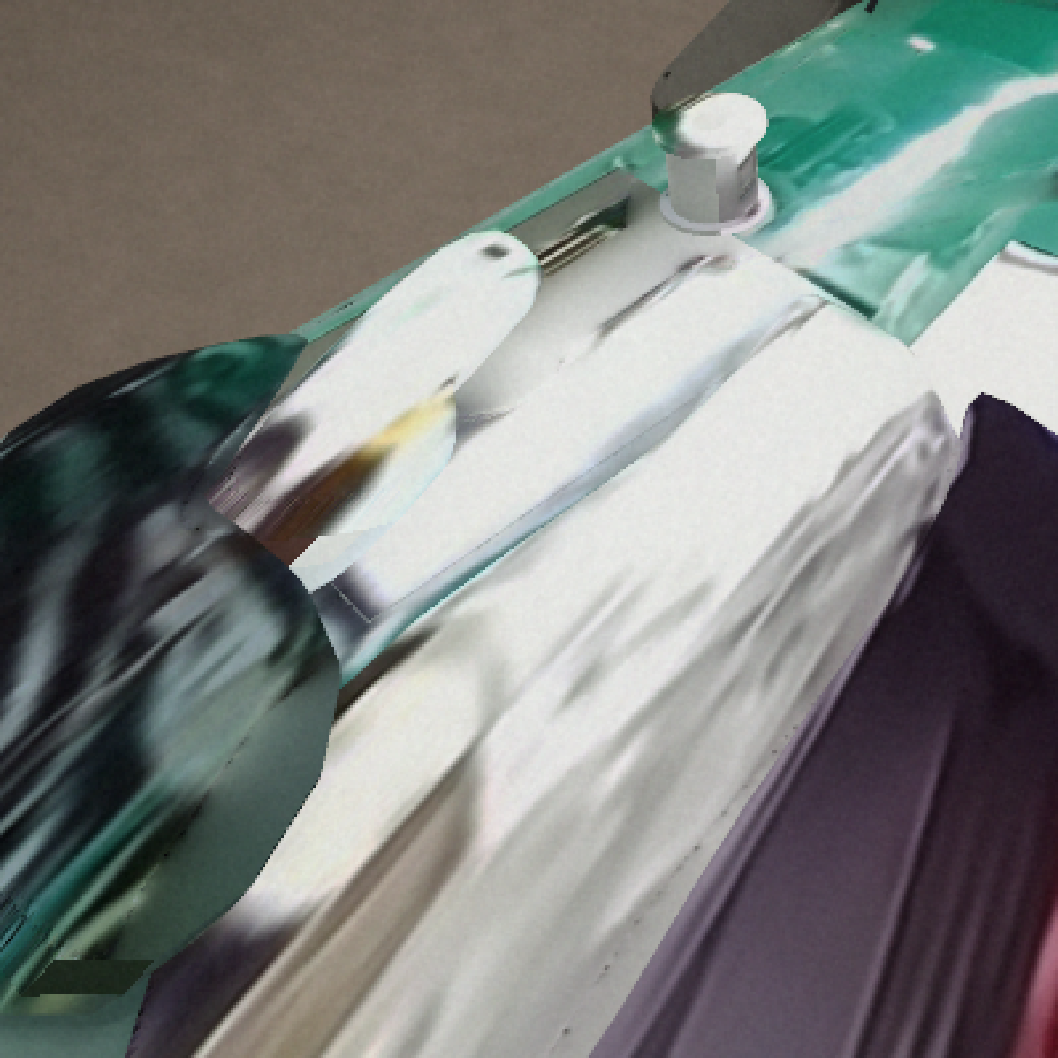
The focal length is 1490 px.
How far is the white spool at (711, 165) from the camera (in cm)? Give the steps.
Real size ~ 9.5 cm
Endpoints: (707, 92), (715, 235)
Size in pixels = sqrt((715 - 707)**2 + (235 - 92)**2) = 143 px
Depth = focal length * real size / size in pixels = 1490 * 9.5 / 143 = 99.0 cm
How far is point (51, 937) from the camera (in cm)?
63.7
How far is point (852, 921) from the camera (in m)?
0.604
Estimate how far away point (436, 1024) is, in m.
0.597
